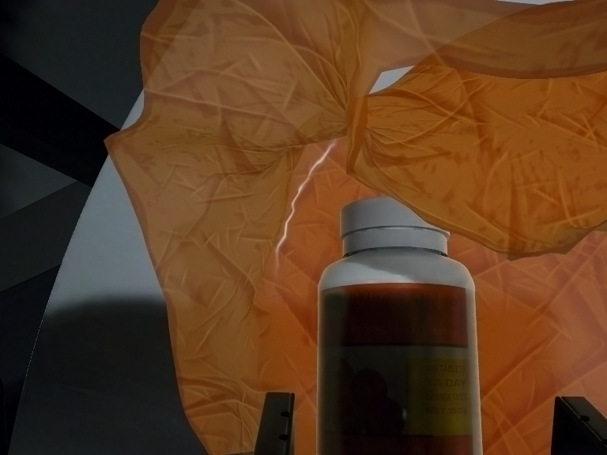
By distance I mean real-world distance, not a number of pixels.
<question>How long would a straight line from the spot at pixel (430, 437) to the spot at pixel (58, 251) be?</question>
<answer>1652 millimeters</answer>
<question>Tell me the distance from the camera to the spot at pixel (376, 257).</question>
<answer>198 millimeters</answer>
<question>Checking: how far is the spot at pixel (58, 251) from my camera right now?</question>
<answer>1680 millimeters</answer>
<question>Are the camera and the spot at pixel (574, 453) more than 100 millimeters apart? Return a boolean.</question>
<answer>True</answer>
<question>From the camera, how far is the spot at pixel (36, 216)?</question>
<answer>1743 millimeters</answer>
<question>Depth check: which is nearer the camera, the spot at pixel (397, 72) or the spot at pixel (430, 437)?</question>
<answer>The spot at pixel (430, 437)</answer>
<question>Quick one: depth of the spot at pixel (123, 237)?</question>
<answer>300 millimeters</answer>
